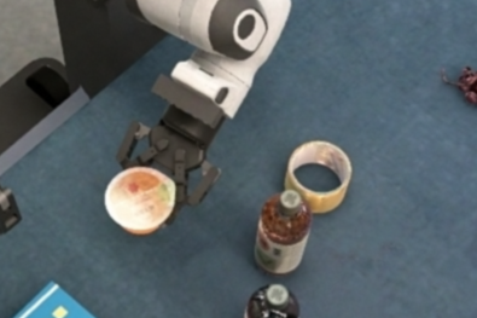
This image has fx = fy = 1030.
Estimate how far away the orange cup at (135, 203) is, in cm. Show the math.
Actual size ~ 9.0 cm
Opposite edges: (121, 226), (158, 171)
Size in the image = sqrt((158 - 121)**2 + (226 - 171)**2) = 66 px
Distance from the camera = focal length * actual size / size in the image = 1030 * 9.0 / 66 = 140.5 cm
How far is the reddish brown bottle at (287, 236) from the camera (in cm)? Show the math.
Actual size ~ 6.7 cm
Opposite edges: (258, 229), (306, 241)
Size in the image = sqrt((306 - 258)**2 + (241 - 229)**2) = 49 px
Distance from the camera = focal length * actual size / size in the image = 1030 * 6.7 / 49 = 140.8 cm
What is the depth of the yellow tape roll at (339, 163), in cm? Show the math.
Actual size ~ 8.6 cm
Opposite edges: (288, 166), (346, 186)
Size in the image = sqrt((346 - 288)**2 + (186 - 166)**2) = 61 px
Distance from the camera = focal length * actual size / size in the image = 1030 * 8.6 / 61 = 145.2 cm
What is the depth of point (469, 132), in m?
1.54
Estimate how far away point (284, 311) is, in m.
1.25
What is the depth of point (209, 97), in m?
1.27
